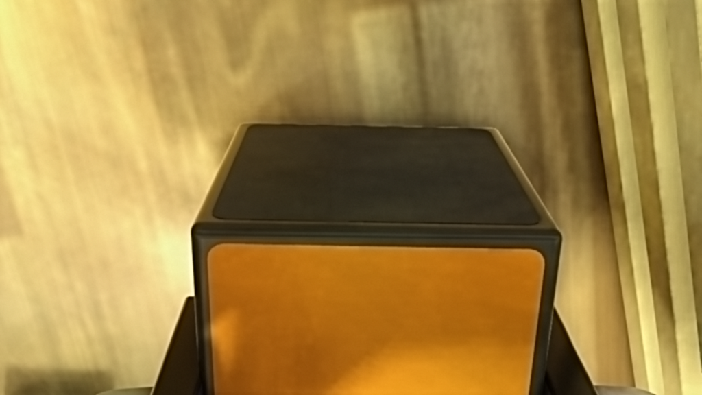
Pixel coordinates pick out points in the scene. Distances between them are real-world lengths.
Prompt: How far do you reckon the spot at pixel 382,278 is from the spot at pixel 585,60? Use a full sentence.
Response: The vector from the spot at pixel 382,278 to the spot at pixel 585,60 has a length of 7.7cm.

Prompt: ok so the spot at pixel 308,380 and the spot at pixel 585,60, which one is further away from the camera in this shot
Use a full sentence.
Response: Comparing how far the spot at pixel 308,380 and the spot at pixel 585,60 are from the camera, the farther is the spot at pixel 585,60.

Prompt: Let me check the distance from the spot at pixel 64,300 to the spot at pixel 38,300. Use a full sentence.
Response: The distance separating the spot at pixel 64,300 and the spot at pixel 38,300 is roughly 0.6cm.

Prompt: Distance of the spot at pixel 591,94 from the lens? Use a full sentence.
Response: The z-distance from the camera to the spot at pixel 591,94 is 16.6cm.

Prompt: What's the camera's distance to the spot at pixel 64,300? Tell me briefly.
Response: The scene depth at the spot at pixel 64,300 is 18.4cm.

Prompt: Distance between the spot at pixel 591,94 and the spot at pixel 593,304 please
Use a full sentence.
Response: The segment joining the spot at pixel 591,94 and the spot at pixel 593,304 has a length of 5.1cm.

